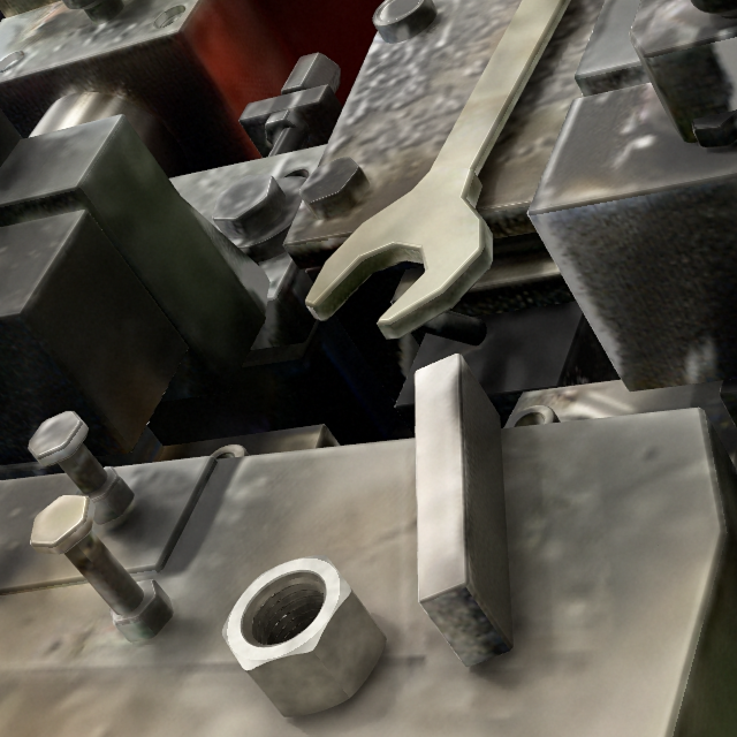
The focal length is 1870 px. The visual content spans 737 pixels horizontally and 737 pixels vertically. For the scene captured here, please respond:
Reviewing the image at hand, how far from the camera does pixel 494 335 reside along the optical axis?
561 mm

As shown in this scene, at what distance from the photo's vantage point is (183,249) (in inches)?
22.87

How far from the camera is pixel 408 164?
0.60m

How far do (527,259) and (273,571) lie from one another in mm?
204

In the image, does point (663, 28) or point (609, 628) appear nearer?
point (609, 628)

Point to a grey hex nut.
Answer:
(308, 640)

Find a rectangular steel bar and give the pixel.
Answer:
[468,532]

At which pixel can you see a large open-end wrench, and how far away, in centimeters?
[380, 242], 55.0 centimeters

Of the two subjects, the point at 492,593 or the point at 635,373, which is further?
the point at 635,373

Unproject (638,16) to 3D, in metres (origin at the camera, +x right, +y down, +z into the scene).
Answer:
(0.060, -0.078, 0.414)

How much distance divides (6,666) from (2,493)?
0.07 meters

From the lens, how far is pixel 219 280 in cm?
59.4

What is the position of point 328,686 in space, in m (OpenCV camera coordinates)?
(-0.008, 0.063, 0.368)

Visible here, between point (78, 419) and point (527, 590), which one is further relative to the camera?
point (78, 419)

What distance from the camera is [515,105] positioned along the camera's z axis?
0.59m

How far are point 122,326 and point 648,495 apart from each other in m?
0.23

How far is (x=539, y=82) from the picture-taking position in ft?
1.95

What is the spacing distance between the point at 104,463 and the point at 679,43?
0.790ft

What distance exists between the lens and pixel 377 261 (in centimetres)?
55.1

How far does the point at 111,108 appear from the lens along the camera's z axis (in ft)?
2.62
